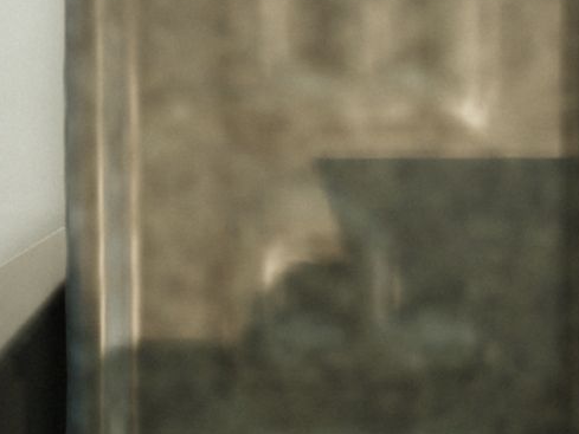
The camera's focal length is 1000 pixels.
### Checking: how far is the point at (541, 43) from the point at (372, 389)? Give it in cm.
3.4 cm

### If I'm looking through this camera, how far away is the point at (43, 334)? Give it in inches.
3.3 in

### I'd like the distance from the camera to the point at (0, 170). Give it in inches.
4.7 in

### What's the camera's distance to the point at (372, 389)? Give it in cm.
8.7 cm

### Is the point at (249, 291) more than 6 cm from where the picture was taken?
yes

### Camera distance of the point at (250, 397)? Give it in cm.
8.7 cm

